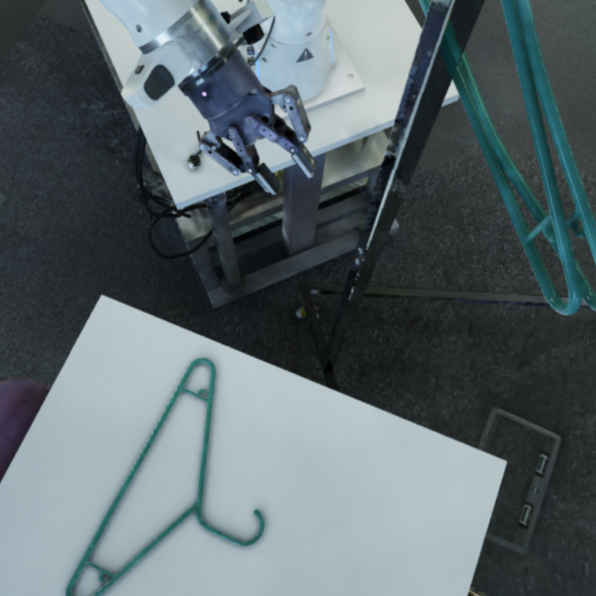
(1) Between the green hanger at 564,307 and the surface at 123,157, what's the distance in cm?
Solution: 179.8
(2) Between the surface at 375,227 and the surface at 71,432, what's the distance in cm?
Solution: 62.8
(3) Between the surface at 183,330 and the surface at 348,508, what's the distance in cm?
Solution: 40.5
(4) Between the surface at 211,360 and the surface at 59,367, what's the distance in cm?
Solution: 90.7
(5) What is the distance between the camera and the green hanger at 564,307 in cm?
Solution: 41.5
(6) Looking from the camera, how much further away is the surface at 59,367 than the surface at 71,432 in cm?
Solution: 76.9
